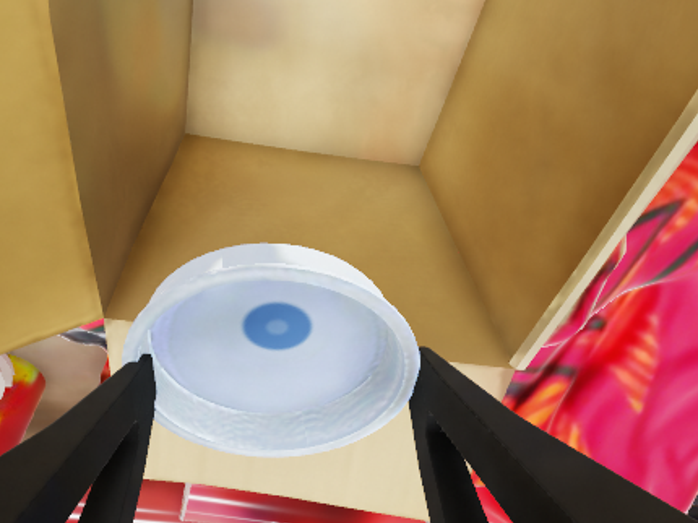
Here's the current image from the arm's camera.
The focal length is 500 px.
The width of the tube cap is 2.4 inches.
Measured from the camera, the tube cap is 4.6 inches away.
